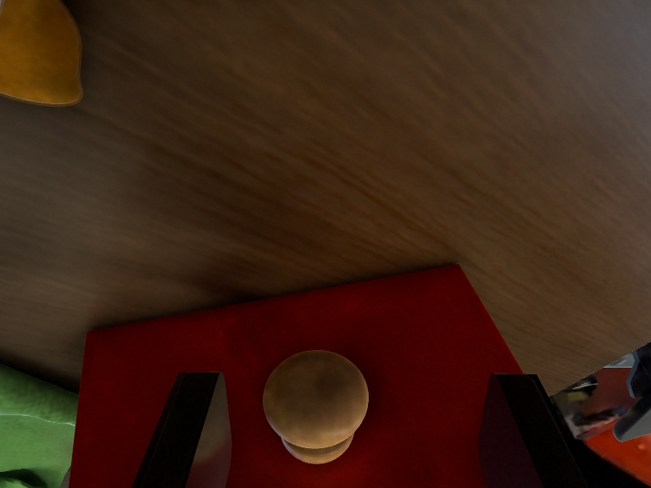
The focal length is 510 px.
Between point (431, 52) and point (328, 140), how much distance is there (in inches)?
1.12

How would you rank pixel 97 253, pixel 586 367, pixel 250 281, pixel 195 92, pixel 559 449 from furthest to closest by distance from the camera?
1. pixel 586 367
2. pixel 250 281
3. pixel 97 253
4. pixel 195 92
5. pixel 559 449

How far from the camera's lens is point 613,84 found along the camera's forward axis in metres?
0.122

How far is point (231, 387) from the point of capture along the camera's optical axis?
0.131 meters

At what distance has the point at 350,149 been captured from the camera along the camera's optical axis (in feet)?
0.387

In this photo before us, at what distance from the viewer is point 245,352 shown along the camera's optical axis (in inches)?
5.45

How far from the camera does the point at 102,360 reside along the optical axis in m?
0.137

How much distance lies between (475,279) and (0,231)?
140 millimetres

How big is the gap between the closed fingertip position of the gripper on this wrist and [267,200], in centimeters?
5.4

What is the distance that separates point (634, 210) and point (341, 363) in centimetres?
11.9

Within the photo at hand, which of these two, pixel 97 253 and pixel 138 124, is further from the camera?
pixel 97 253

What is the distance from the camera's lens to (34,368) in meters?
0.154

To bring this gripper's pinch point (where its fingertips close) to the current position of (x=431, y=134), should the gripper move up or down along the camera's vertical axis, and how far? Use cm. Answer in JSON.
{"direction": "up", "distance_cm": 5.6}

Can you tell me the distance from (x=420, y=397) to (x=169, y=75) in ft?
0.313

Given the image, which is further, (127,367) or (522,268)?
(522,268)

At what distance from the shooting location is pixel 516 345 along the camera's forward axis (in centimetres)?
22.7

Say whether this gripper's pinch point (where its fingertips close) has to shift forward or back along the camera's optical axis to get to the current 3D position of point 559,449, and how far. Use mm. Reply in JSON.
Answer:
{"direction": "back", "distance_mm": 23}

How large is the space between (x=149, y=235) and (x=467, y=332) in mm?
90

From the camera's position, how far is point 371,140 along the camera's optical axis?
0.385ft

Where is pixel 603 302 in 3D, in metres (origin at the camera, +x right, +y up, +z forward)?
(0.119, -0.025, 0.215)

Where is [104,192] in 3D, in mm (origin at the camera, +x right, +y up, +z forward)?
(-48, 11, 111)

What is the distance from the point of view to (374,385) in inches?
5.19

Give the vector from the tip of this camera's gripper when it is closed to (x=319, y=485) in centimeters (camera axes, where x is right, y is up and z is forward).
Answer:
(-0.7, -2.5, 2.0)

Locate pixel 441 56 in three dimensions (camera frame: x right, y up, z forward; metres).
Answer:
(0.024, 0.039, 0.105)

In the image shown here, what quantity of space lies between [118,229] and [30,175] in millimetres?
22

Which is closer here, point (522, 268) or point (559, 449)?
point (559, 449)

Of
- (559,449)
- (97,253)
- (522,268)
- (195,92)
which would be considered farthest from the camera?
(522,268)
